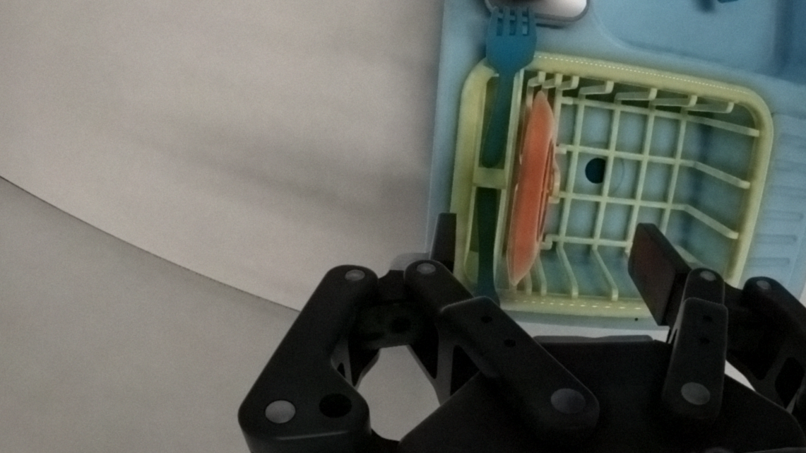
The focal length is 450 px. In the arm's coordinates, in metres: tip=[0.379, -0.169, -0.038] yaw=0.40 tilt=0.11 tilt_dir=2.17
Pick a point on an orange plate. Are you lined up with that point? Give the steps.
Orange plate: pixel (541, 149)
Where the gripper would land: (536, 214)
Gap right in the picture ≈ 0.000 m
Gap up in the picture ≈ 0.027 m
Picture right, in the arm's axes = (cos(yaw), sin(yaw)) = (cos(0.40), sin(0.40)) = (0.921, 0.389)
Picture up, in the arm's axes = (-sin(yaw), cos(yaw)) = (-0.389, 0.921)
Move = gap right × picture right + gap up × picture up = 0.000 × (0.921, 0.389) + 0.027 × (-0.389, 0.921) = (-0.011, 0.025) m
New position = tip + move = (0.379, -0.169) + (-0.011, 0.025) = (0.368, -0.144) m
Distance to move = √((-0.011)² + 0.025²) = 0.027 m
Lined up (within 0.02 m)? 0.027 ≥ 0.02, so no
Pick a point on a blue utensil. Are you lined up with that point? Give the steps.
Blue utensil: pixel (488, 212)
Where the gripper would land: (536, 214)
Gap right in the picture ≈ -0.018 m
Gap up in the picture ≈ -0.020 m
Picture right, in the arm's axes = (cos(yaw), sin(yaw)) = (cos(0.40), sin(0.40)) = (0.921, 0.389)
Picture up, in the arm's axes = (-sin(yaw), cos(yaw)) = (-0.389, 0.921)
Move = gap right × picture right + gap up × picture up = -0.018 × (0.921, 0.389) + (-0.020) × (-0.389, 0.921) = (-0.009, -0.025) m
New position = tip + move = (0.379, -0.169) + (-0.009, -0.025) = (0.370, -0.194) m
Distance to move = √((-0.009)² + (-0.025)²) = 0.027 m
Lined up (within 0.02 m)? 0.027 ≥ 0.02, so no
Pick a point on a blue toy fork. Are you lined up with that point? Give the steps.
Blue toy fork: pixel (514, 45)
Where the gripper would land: (536, 214)
Gap right in the picture ≈ -0.012 m
Gap up in the picture ≈ 0.071 m
Picture right, in the arm's axes = (cos(yaw), sin(yaw)) = (cos(0.40), sin(0.40)) = (0.921, 0.389)
Picture up, in the arm's axes = (-sin(yaw), cos(yaw)) = (-0.389, 0.921)
Move = gap right × picture right + gap up × picture up = -0.012 × (0.921, 0.389) + 0.071 × (-0.389, 0.921) = (-0.039, 0.061) m
New position = tip + move = (0.379, -0.169) + (-0.039, 0.061) = (0.340, -0.108) m
Distance to move = √((-0.039)² + 0.061²) = 0.072 m
Lined up (within 0.02 m)? 0.072 ≥ 0.02, so no
